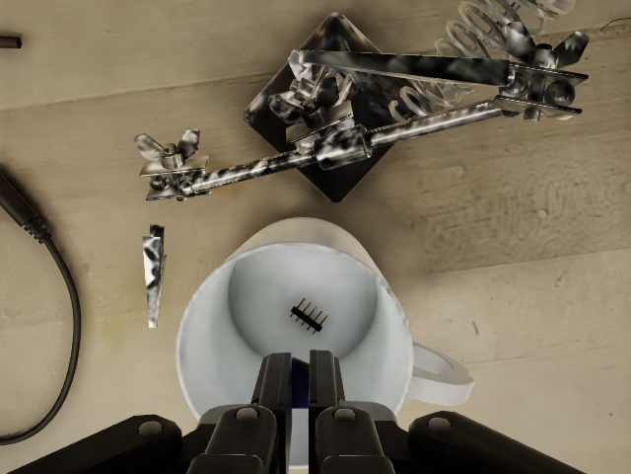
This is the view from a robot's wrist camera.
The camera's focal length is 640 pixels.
I want to know how far the small black pin header near (312, 321) is from the camera. In meters, please. Roughly is fine. Answer in a sentence.
The range from the camera to the small black pin header near (312, 321) is 0.26 meters.
I want to know how far the black cable near (19, 212) is from the camera. In meters, please. Roughly is fine. Answer in a sentence.
The range from the camera to the black cable near (19, 212) is 0.26 meters.
I want to know how far pixel (585, 438) is from the camera. In meters, please. Roughly is fine. Answer in a sentence.
The range from the camera to pixel (585, 438) is 0.29 meters.
I want to know how far pixel (242, 167) is from the camera. In meters, please. Roughly is fine. Answer in a sentence.
The range from the camera to pixel (242, 167) is 0.20 meters.
I want to know how far the soldering stand near (312, 111) is from the camera. In meters, please. Roughly is fine. Answer in a sentence.
The range from the camera to the soldering stand near (312, 111) is 0.19 meters.
